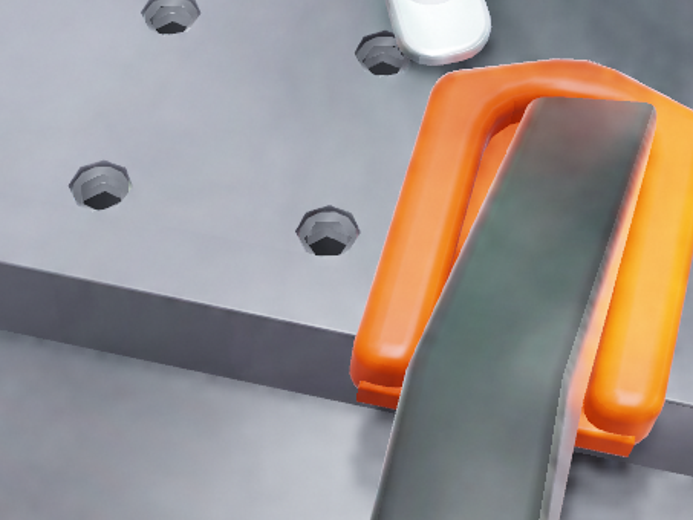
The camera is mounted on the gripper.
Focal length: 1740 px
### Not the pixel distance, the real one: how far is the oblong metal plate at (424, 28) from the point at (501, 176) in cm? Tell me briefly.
Roughly 3 cm.

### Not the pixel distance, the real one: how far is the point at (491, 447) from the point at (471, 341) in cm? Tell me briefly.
Roughly 1 cm.

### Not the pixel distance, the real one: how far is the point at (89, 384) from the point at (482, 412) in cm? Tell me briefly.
Roughly 7 cm.

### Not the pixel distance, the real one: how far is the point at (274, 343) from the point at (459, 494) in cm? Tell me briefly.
Roughly 5 cm.

